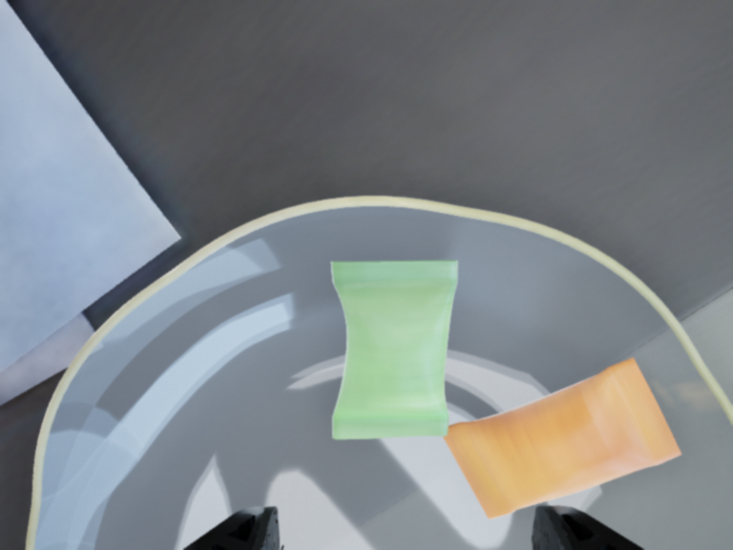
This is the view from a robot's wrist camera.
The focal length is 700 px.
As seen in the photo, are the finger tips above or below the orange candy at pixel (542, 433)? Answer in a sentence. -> The finger tips appear below the orange candy at pixel (542, 433) in the photo.
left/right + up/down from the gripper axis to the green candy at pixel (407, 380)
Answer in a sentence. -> It's 0.003 m right and 0.013 m down in the gripper's frame.
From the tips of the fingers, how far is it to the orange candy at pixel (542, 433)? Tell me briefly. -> roughly 0.060 m
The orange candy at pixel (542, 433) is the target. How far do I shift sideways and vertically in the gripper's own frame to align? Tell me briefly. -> It's 0.032 m right and 0.024 m down.
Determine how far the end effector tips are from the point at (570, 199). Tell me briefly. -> Around 0.089 m, I'd say.
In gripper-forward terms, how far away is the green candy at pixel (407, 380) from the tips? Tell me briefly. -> About 0.049 m.
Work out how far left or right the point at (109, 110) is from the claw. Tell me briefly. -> Close to 0.064 m left.
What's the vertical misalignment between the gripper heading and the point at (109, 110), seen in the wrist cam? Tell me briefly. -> A correction of 0.035 m up.
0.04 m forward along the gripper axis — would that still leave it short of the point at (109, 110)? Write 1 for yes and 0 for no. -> 1
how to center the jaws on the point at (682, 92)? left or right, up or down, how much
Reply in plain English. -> 0.065 m right and 0.039 m up to line up with the point at (682, 92).
